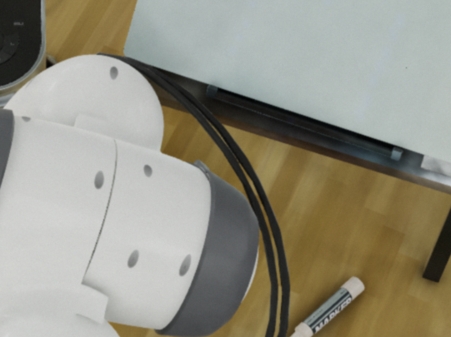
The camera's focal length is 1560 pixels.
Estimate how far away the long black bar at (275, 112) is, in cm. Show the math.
Physical span: about 20.7 cm
Opposite edges: (206, 90), (401, 154)
Apparent span = sqrt((401 - 206)^2 + (154 - 90)^2) = 205 px
Distance from the camera = focal length * physical span / apparent span = 1560 * 20.7 / 205 = 157.5 cm
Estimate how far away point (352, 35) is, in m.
1.559
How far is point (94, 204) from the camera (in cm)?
90.5
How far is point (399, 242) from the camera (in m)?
1.742
